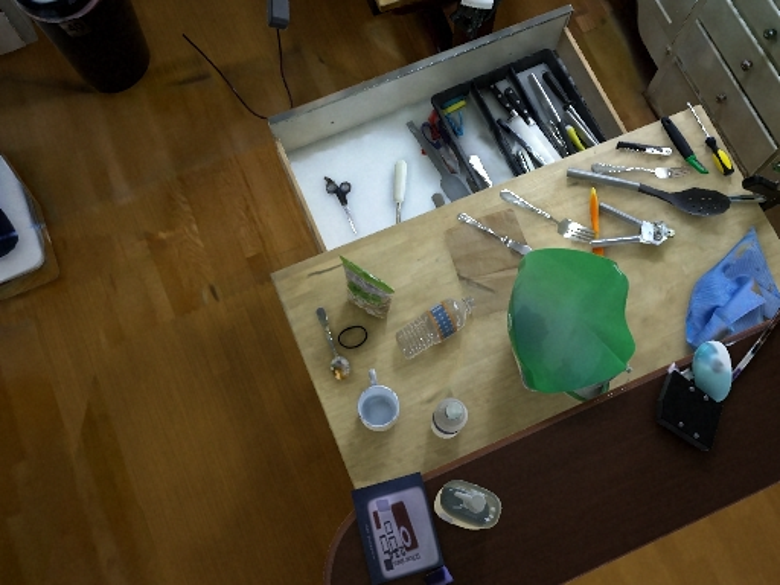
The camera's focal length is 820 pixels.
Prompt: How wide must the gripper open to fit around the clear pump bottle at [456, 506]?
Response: The real width of the clear pump bottle at [456, 506] is roughly 0.10 m.

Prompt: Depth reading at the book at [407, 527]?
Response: As far as I can tell, the book at [407, 527] is 1.45 m from the camera.

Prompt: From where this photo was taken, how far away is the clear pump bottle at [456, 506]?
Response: The camera sees the clear pump bottle at [456, 506] at a depth of 1.27 m.

